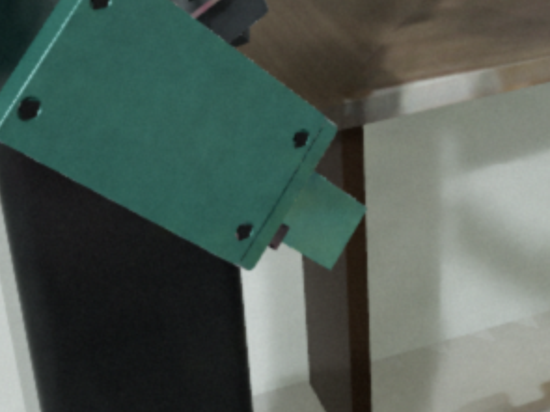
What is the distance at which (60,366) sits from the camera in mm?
788

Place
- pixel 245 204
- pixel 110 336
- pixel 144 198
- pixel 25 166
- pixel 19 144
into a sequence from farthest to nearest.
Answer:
pixel 110 336 > pixel 25 166 > pixel 245 204 > pixel 144 198 > pixel 19 144

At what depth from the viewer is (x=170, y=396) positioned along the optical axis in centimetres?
83.2

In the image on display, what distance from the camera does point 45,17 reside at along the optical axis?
0.26 metres

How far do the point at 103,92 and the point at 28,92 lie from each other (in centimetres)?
1.8

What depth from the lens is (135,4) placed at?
26.0 cm

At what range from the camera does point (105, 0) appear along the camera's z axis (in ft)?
0.84

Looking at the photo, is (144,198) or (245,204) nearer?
(144,198)

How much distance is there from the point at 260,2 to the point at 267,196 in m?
0.08

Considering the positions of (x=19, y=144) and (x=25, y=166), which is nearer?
(x=19, y=144)

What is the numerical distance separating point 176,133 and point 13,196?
0.46 metres

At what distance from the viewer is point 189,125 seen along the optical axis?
282mm

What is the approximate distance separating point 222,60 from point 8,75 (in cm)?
5.0

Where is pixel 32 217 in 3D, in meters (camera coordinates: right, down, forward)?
(-0.139, 0.006, 0.730)

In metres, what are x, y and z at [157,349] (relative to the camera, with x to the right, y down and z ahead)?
(-0.075, 0.092, 0.809)

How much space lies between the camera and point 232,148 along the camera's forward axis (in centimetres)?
29.4

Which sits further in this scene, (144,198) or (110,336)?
(110,336)

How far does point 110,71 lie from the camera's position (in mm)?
263

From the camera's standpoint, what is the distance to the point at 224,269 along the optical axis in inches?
31.45

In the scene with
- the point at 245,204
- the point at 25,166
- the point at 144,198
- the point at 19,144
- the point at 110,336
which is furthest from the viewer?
the point at 110,336

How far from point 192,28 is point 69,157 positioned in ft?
0.13

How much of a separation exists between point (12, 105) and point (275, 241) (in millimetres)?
90

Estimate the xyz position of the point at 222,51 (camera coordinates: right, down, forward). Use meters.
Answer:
(-0.012, -0.035, 0.280)
